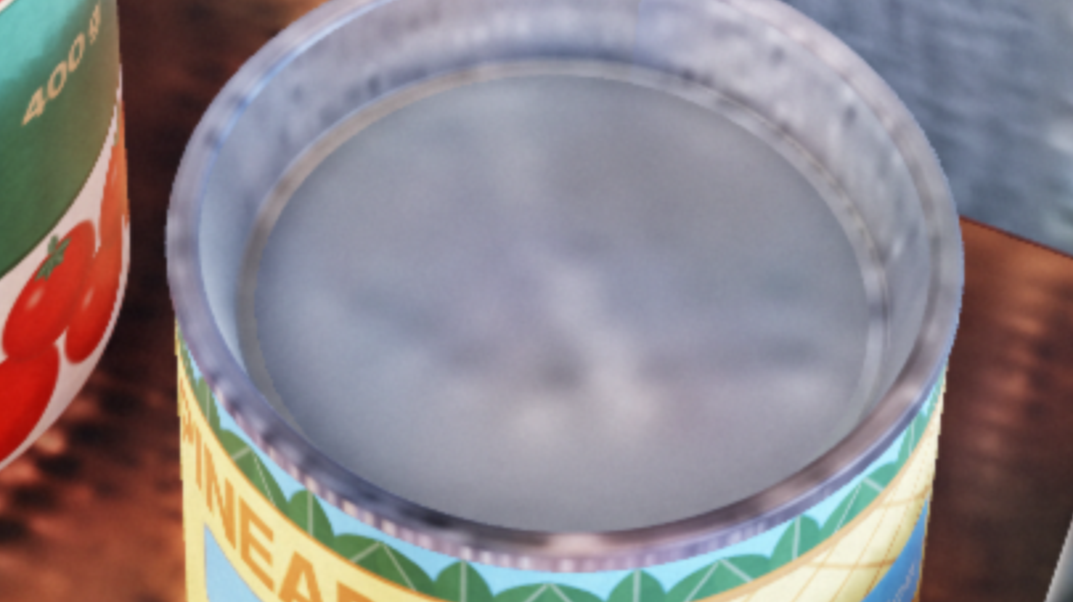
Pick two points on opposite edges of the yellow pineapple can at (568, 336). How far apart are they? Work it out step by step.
Physical size ≈ 6.4 cm
Edge pixels: (177, 336), (953, 336)
Size in the image = 953 − 177 = 776 px
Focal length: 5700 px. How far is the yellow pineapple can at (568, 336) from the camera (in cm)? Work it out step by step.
Distance from the camera = focal length × physical size / size in the image = 5700 × 6.4 / 776 = 47.0 cm
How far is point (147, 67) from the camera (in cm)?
56.0
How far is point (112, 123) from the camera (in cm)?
52.0
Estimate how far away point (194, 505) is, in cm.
49.2
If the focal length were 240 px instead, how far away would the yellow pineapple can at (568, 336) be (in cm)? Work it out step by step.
Distance from the camera = focal length × physical size / size in the image = 240 × 6.4 / 776 = 2.0 cm
